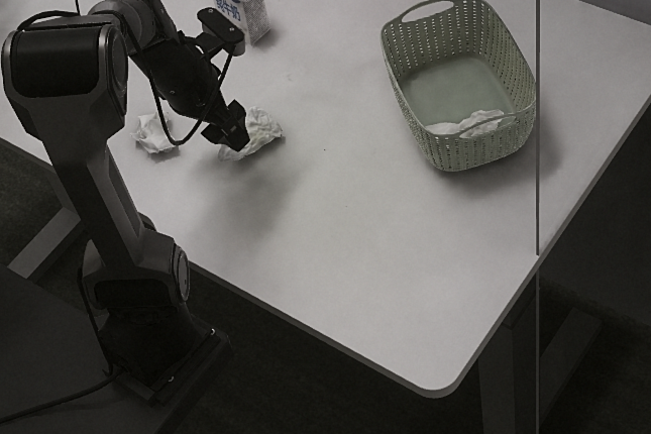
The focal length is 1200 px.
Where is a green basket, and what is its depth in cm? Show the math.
Location: (458, 81)
Edge pixels: (399, 106), (521, 53)
Size in the image = √((521 - 399)² + (106 - 53)²) = 133 px
Physical size ≈ 16.0 cm
Depth = focal length · physical size / size in the image = 1200 · 16.0 / 133 = 144.4 cm
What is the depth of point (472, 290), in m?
1.352
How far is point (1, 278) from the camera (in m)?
1.437
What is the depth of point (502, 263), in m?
1.367
